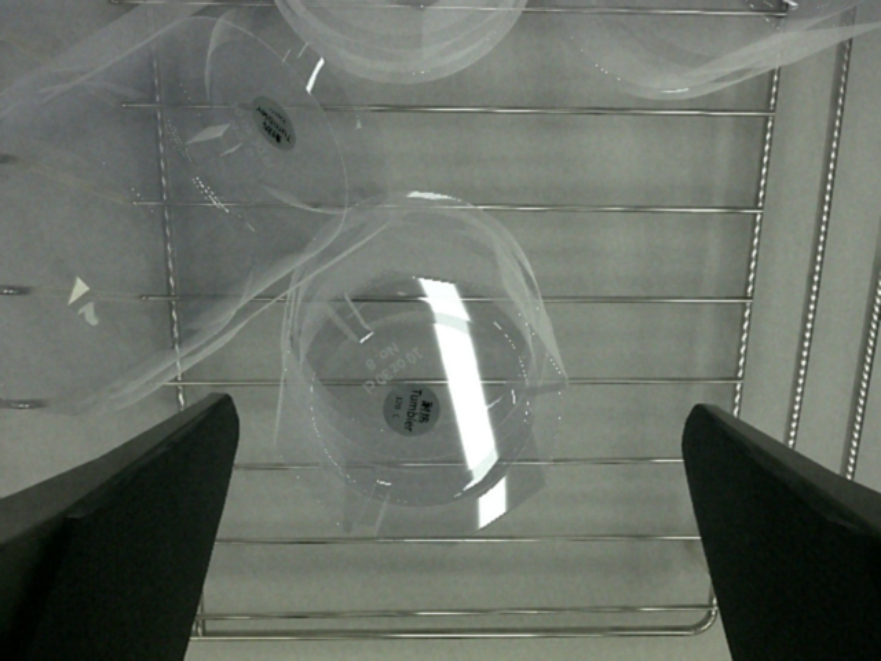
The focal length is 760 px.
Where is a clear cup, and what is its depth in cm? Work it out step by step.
Location: (395, 360)
Edge pixels: (280, 349), (568, 385)
Apparent size = √((568 - 280)² + (385 - 349)²) = 290 px
Physical size ≈ 6.2 cm
Distance = focal length · physical size / apparent size = 760 · 6.2 / 290 = 16.2 cm
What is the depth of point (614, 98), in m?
0.264
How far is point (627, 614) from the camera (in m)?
0.318
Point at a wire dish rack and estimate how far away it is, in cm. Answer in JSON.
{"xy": [742, 349], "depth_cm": 26.3}
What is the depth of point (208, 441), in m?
0.132
